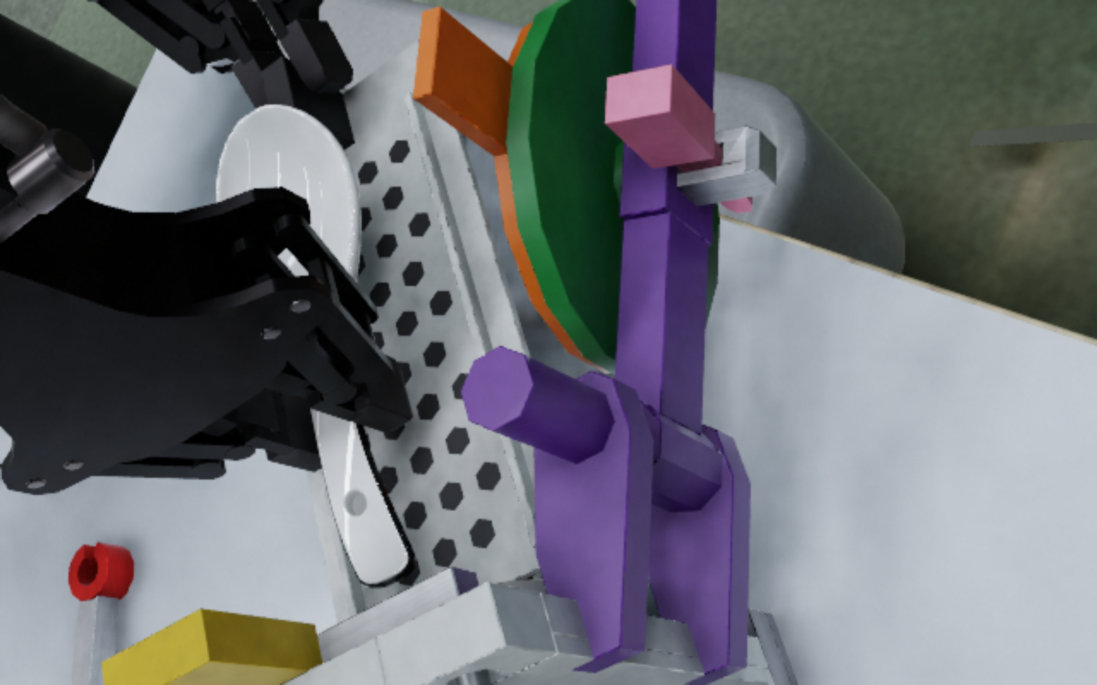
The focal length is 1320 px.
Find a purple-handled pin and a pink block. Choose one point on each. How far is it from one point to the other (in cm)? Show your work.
Purple-handled pin: pixel (561, 427), depth ≈ 24.6 cm
Pink block: pixel (655, 107), depth ≈ 26.9 cm
Gap in the image plane ≈ 6.7 cm
Depth gap = 26.9 - 24.6 = 2.3 cm
Straight-line distance = √(gap in the image plane² + depth gap²) = √(6.7² + 2.3²) = 7.1 cm
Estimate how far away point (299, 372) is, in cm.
29.4
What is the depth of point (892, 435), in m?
0.338
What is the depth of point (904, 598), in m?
0.325
